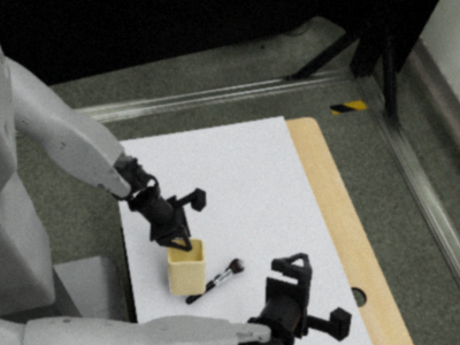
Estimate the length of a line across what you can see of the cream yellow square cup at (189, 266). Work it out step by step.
Real size ~ 8.1 cm
Edge pixels: (167, 266), (205, 266)
Apparent size = 205 - 167 = 38 px
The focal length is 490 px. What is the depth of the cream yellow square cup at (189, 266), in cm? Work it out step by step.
Depth = focal length * real size / apparent size = 490 * 8.1 / 38 = 104.4 cm
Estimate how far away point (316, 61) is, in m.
2.208
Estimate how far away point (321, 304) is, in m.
1.131
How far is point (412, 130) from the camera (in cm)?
219.0
